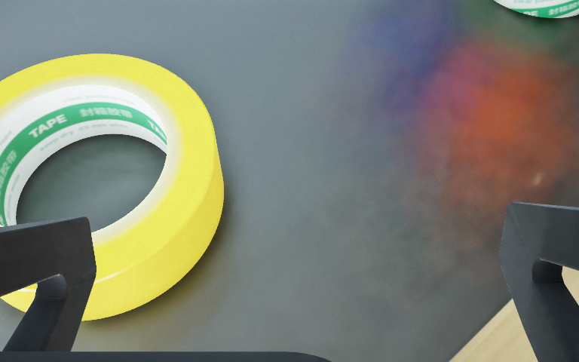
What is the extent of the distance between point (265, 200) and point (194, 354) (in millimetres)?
216

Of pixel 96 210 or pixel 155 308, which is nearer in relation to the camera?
pixel 155 308

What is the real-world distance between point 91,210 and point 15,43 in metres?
0.128

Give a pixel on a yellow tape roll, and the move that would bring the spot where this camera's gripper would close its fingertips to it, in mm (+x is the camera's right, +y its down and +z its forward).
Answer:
(124, 96), offset (-77, -51, 125)

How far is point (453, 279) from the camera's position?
0.228 metres

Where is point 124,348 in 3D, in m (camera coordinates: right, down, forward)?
(-0.067, 0.068, 0.210)

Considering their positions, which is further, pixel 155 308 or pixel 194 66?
pixel 194 66

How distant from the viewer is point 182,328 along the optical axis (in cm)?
21.5

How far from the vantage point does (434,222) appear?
24.2 centimetres

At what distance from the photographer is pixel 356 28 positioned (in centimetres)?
31.0

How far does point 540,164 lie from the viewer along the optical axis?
0.260 meters

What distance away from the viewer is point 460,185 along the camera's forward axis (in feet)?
0.830

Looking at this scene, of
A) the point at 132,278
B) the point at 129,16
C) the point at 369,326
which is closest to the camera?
the point at 132,278

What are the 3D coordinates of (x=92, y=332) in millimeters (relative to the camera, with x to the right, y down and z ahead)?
(-82, 63, 213)

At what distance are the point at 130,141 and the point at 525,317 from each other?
0.697 feet

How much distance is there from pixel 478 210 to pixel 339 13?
149mm

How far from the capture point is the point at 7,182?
23.5 centimetres

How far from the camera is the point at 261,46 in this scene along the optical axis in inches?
11.85
